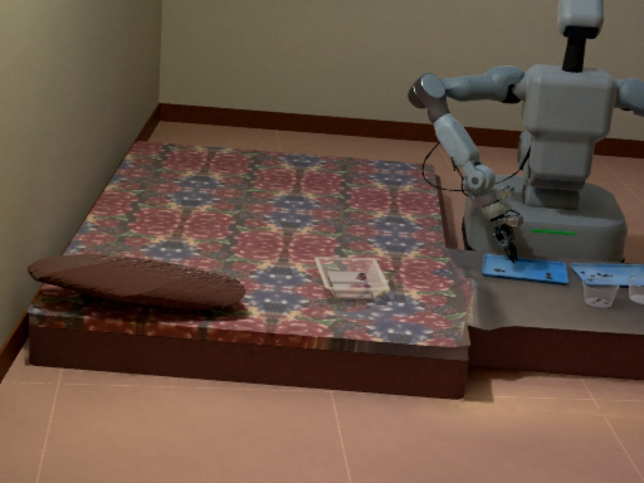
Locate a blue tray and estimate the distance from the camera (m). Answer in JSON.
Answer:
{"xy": [516, 269], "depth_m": 4.806}

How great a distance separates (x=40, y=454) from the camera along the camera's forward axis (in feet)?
12.06

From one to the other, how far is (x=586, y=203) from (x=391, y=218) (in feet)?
2.40

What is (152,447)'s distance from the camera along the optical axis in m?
3.76

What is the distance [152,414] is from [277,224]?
1302 mm

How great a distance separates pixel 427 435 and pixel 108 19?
7.633 feet

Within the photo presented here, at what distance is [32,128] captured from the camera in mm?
4260

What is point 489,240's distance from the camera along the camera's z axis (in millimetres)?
5146

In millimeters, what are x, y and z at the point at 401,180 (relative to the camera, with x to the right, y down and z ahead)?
(325, -248, 5753)

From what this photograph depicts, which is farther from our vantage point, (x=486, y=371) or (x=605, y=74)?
(x=605, y=74)

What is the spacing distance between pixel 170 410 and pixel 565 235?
1.79 meters

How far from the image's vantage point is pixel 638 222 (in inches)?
237.09

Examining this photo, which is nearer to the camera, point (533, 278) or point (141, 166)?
point (533, 278)

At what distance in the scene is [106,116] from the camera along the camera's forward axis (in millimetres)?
5553

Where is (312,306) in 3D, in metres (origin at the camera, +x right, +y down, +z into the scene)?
(-0.029, 0.199, 4.354)

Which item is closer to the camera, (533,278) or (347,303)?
(347,303)

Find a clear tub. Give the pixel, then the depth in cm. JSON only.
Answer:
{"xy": [596, 294], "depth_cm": 450.2}

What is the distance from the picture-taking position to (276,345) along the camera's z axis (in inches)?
163.12

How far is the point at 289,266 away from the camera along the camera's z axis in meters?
4.69
